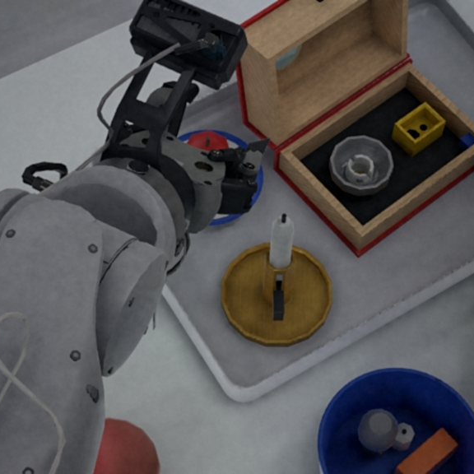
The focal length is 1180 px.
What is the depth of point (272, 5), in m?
0.980
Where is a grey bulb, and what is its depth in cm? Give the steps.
Location: (377, 436)
Opposite edges: (358, 425), (394, 439)
Size in pixels = √((394 − 358)² + (439 − 425)²) = 39 px
Actual size ≈ 2.9 cm
Distance = focal length × actual size ÷ size in pixels = 1180 × 2.9 ÷ 39 = 87.7 cm
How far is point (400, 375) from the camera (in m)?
0.917
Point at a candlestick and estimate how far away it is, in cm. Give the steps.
Location: (297, 307)
Opposite edges: (221, 295), (332, 295)
Size in pixels = 332 − 221 = 111 px
Actual size ≈ 9.4 cm
Distance = focal length × actual size ÷ size in pixels = 1180 × 9.4 ÷ 111 = 99.9 cm
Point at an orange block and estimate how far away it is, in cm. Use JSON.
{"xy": [443, 446], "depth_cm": 91.6}
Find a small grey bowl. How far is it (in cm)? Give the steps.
Location: (354, 142)
Opposite edges: (331, 155), (390, 175)
Size in pixels = √((390 − 331)² + (175 − 155)²) = 62 px
Actual size ≈ 5.5 cm
Distance = focal length × actual size ÷ size in pixels = 1180 × 5.5 ÷ 62 = 104.7 cm
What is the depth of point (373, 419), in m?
0.895
